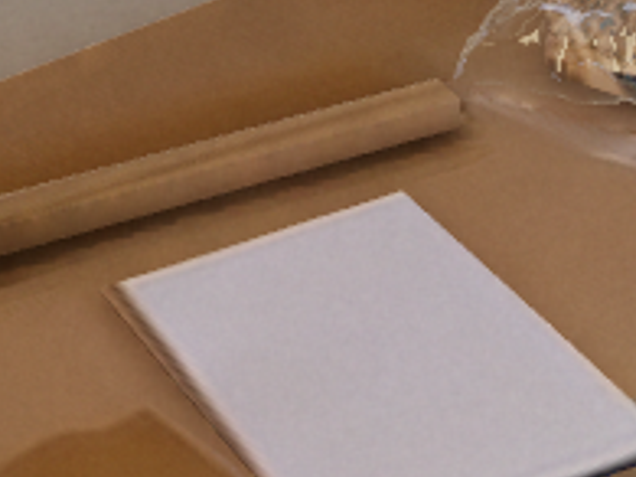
camera to the white paper slip at (393, 361) distance pls
62.8 cm
camera to pixel (484, 223) distance pls
69.3 cm
camera to the brown cardboard strip at (256, 161) distance pls
71.0 cm
camera to pixel (582, 344) distance pls
63.6 cm
